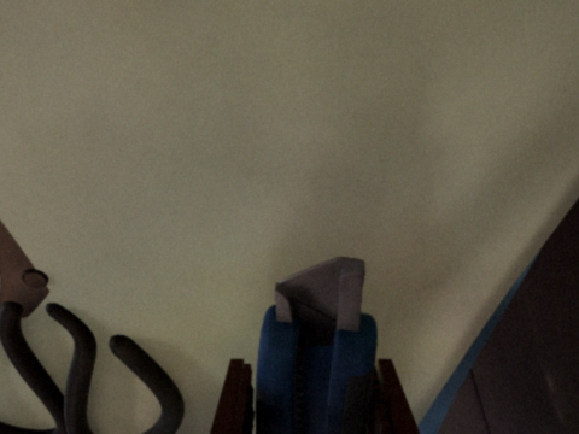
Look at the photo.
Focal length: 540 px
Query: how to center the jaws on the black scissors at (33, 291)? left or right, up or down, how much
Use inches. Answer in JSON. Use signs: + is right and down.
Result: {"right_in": -3.5, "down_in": -0.9}
